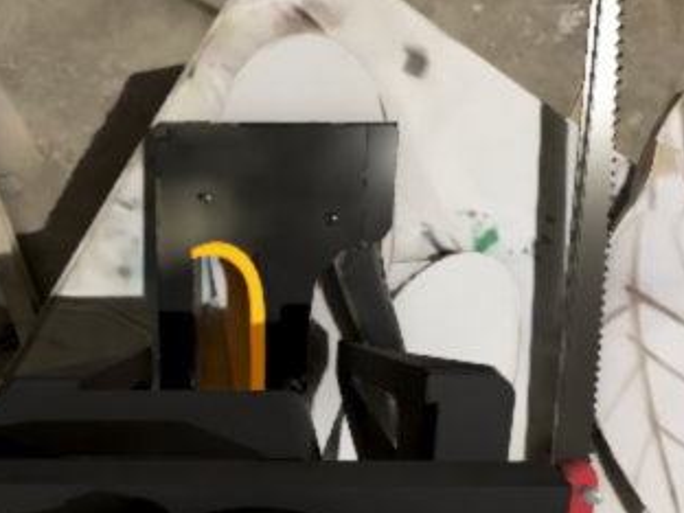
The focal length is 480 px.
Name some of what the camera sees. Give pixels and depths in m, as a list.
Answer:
- hand saw [582, 369]: 0.226 m

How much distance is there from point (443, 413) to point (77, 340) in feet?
0.491

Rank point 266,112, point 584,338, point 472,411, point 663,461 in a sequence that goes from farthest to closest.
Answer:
1. point 663,461
2. point 584,338
3. point 266,112
4. point 472,411

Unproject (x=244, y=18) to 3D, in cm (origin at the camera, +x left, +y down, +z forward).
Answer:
(3.8, -9.1, 17.0)

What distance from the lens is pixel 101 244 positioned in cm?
17.8

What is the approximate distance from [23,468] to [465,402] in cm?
9.1

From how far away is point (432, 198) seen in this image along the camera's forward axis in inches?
8.14

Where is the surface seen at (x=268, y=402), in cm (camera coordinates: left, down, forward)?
(1.7, 3.0, 10.3)

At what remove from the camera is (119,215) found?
0.580 feet

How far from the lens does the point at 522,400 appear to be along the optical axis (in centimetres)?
24.1

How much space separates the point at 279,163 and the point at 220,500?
0.361ft

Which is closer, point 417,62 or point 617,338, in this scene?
point 417,62

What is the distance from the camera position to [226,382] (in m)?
0.201

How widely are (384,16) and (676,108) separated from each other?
119 millimetres

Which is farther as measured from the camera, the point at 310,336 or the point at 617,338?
the point at 617,338

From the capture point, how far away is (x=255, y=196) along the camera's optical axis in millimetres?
163

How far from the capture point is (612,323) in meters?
0.231

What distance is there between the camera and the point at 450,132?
0.201 m
